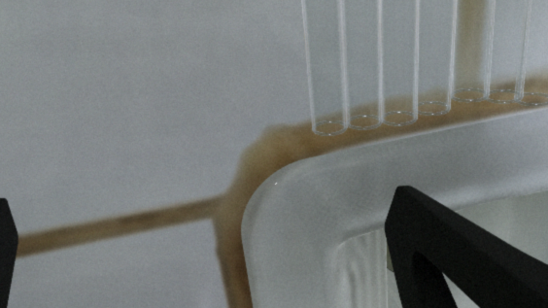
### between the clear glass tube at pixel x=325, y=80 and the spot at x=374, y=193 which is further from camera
The spot at x=374, y=193.

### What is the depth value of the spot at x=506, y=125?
0.190 m.

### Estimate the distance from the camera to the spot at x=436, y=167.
0.189 m.

